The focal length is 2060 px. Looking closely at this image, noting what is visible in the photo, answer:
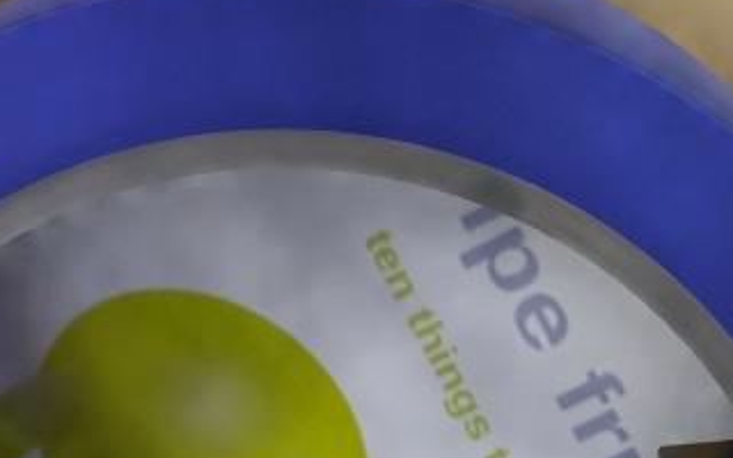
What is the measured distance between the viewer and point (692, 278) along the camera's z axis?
0.144 m

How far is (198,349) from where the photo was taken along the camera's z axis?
19.2 cm

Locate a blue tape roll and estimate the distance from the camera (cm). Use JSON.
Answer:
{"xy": [301, 30], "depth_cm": 14.0}

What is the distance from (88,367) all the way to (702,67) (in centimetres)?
6.6

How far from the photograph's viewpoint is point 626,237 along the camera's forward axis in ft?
0.470

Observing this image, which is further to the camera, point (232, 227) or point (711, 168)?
point (232, 227)

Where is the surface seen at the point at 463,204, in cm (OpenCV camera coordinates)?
(0.9, -0.2, 18.7)

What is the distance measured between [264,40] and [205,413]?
61mm

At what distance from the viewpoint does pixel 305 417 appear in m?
0.193

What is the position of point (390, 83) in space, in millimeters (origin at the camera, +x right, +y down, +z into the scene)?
(2, -10, 141)

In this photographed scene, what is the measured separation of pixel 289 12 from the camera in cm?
14.0

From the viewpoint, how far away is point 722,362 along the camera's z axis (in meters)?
0.146

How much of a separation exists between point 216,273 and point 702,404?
0.153ft

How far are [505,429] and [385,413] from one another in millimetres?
11

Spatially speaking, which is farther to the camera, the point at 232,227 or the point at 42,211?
the point at 232,227

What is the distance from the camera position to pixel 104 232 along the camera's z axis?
0.189 meters

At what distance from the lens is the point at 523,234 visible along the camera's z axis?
0.614ft
